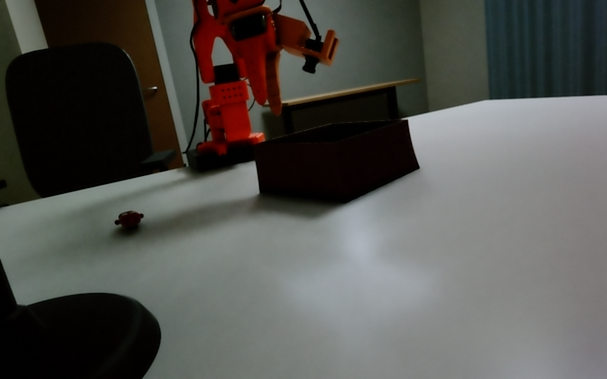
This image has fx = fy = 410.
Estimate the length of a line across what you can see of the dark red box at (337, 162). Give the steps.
Actual size ≈ 16.2 cm
Opposite edges: (258, 183), (412, 144)
Size in the image = √((412 - 258)² + (183 - 144)²) = 159 px
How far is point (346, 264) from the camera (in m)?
0.236
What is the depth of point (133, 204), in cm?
48.3
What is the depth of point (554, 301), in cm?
17.1
